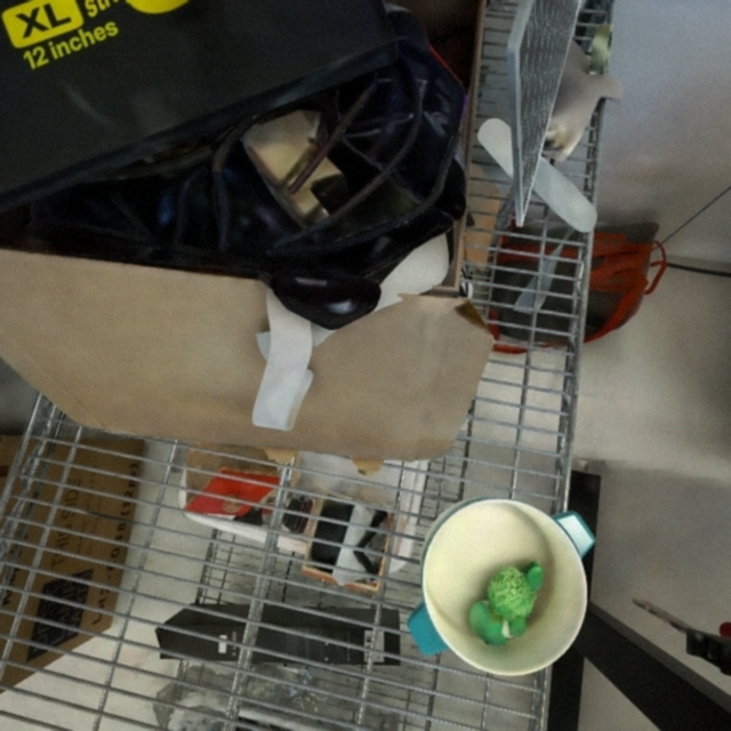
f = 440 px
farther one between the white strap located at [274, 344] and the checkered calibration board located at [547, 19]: The checkered calibration board.
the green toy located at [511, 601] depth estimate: 35.2 cm.
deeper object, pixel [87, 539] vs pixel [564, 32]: Pixel [87, 539].
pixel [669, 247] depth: 115.0 cm.
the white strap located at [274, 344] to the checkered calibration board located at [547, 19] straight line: 30.7 cm.
